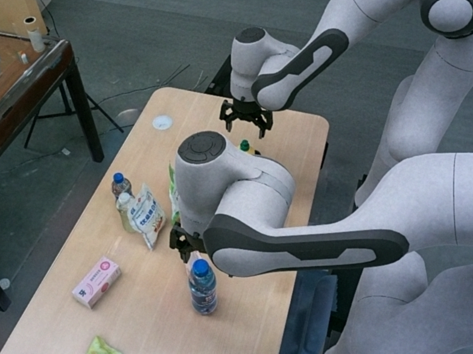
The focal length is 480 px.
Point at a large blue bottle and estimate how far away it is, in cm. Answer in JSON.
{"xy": [203, 297], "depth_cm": 122.9}
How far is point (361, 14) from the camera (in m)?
0.928
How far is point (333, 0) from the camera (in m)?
0.968
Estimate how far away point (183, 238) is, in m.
1.470
